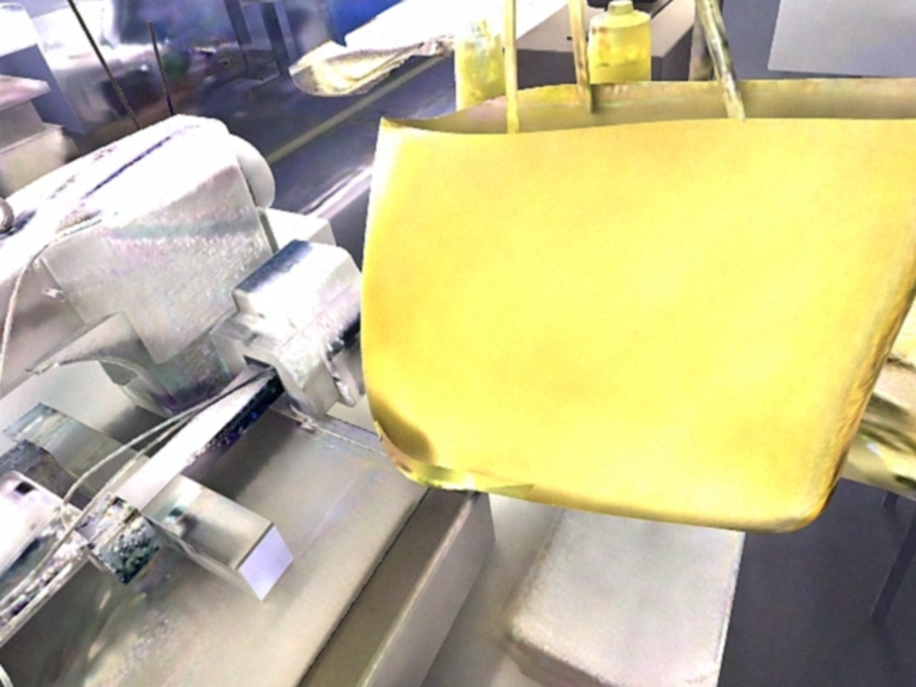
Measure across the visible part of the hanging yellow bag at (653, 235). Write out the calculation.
Real size ≈ 42.9 cm
Endpoints: (397, 118), (892, 346)
Apparent size = √((892 - 397)² + (346 - 118)²) = 545 px
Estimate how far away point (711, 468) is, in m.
0.452
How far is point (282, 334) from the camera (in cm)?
67.7
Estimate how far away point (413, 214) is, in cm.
50.3
